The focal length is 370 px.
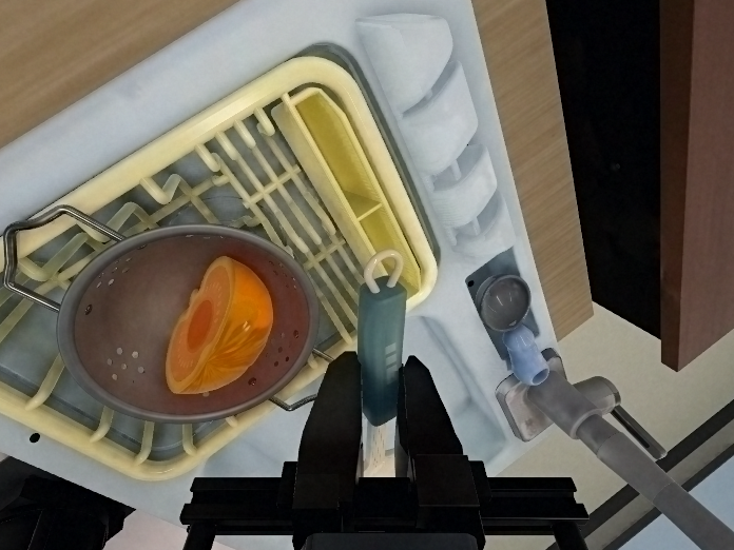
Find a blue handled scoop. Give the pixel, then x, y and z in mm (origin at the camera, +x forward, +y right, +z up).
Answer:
(504, 300), at (251, 93, -17)

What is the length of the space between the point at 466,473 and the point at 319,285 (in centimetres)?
16.5

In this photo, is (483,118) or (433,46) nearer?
(433,46)

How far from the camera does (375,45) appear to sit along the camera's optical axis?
0.138m

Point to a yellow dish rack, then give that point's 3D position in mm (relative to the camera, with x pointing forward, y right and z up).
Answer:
(329, 142), at (171, -17, 61)

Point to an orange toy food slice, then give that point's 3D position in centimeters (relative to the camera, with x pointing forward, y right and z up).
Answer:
(232, 317), at (14.5, -5.2, -1.7)

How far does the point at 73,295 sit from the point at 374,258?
0.112m

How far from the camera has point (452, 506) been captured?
0.086 meters

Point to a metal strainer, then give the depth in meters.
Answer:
(148,287), 0.168 meters

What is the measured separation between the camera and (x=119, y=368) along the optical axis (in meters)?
0.164

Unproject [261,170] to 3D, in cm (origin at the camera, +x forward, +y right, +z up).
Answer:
(19.9, -5.7, 5.6)

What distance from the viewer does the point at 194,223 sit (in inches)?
5.36

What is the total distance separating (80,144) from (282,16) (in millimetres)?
80

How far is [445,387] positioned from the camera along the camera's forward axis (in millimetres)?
356

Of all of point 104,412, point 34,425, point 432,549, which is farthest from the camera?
point 104,412

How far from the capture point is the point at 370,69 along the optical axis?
146 millimetres

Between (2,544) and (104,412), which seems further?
(2,544)

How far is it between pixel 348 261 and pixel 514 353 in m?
0.128

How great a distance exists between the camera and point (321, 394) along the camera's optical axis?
0.366 feet

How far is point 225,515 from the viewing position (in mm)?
92

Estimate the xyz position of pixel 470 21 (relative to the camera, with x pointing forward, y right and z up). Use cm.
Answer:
(15.3, 4.3, 10.5)
